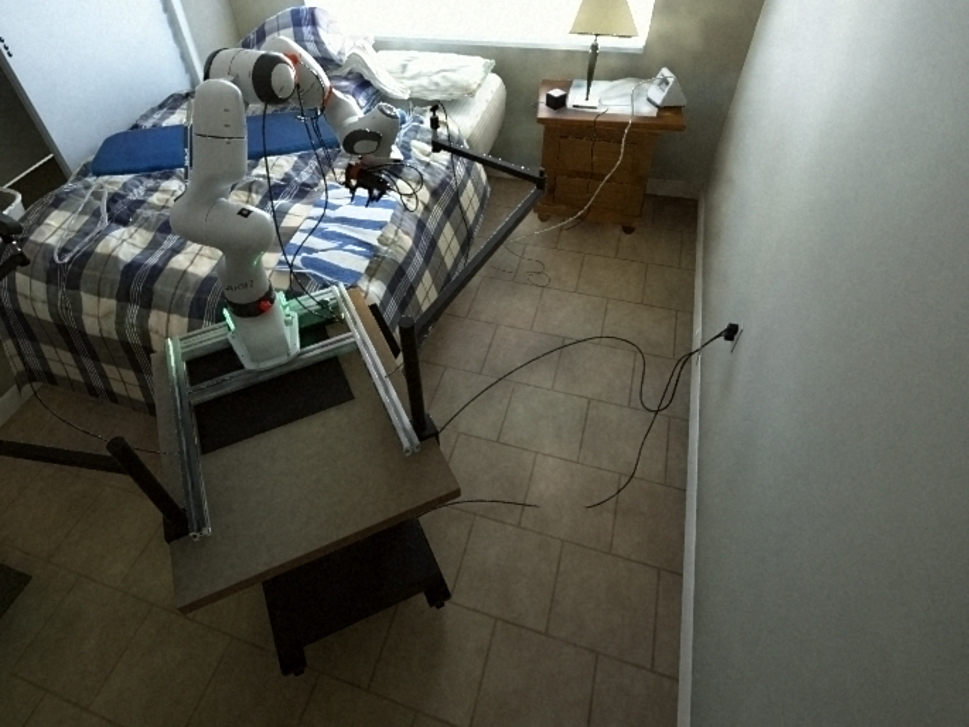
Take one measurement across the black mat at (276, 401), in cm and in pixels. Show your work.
Actual size ≈ 36.7 cm
Edge pixels: (198, 430), (345, 376)
Size in the image = √((345 - 198)² + (430 - 376)²) = 157 px
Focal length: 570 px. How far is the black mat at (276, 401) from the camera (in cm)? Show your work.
Depth = focal length · actual size / size in the image = 570 · 36.7 / 157 = 133.2 cm
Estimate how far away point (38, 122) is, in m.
2.347
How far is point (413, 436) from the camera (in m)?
1.270
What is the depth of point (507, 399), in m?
2.288
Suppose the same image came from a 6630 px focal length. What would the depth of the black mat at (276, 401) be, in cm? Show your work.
Depth = focal length · actual size / size in the image = 6630 · 36.7 / 157 = 1549.8 cm
